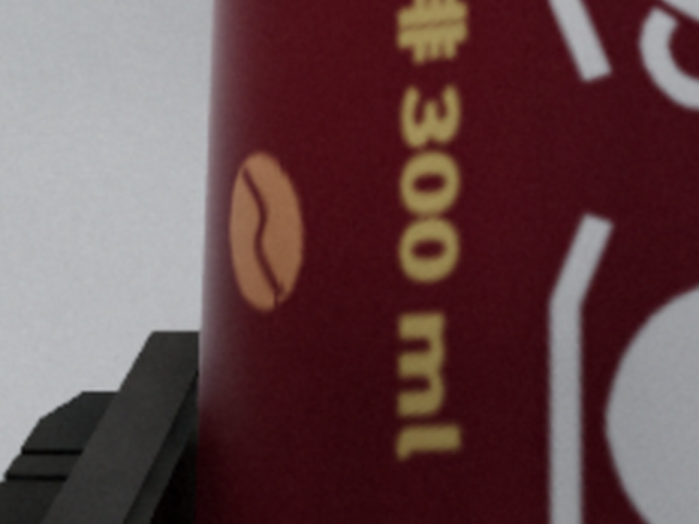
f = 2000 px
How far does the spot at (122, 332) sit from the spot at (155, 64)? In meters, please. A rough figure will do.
approximately 0.05 meters
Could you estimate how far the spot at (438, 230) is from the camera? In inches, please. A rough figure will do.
approximately 5 inches
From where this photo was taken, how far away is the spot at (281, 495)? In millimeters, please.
approximately 125 millimeters
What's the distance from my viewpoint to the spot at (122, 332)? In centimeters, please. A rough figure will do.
approximately 31 centimeters
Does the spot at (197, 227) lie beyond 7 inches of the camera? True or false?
true
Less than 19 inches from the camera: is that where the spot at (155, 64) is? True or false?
true
